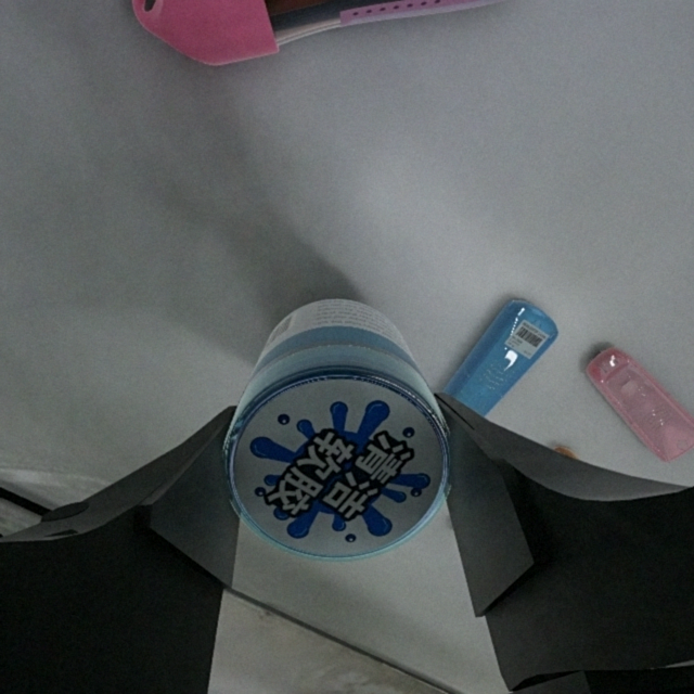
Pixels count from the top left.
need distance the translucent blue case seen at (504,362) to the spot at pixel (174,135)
around 7.1 inches
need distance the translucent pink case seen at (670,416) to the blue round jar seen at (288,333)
around 8.7 inches
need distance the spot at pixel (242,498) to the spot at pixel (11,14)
around 7.6 inches
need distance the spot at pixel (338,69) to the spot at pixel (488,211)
around 3.4 inches
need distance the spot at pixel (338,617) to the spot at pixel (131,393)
around 8.4 inches
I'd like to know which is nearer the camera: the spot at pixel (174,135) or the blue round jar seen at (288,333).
the blue round jar seen at (288,333)
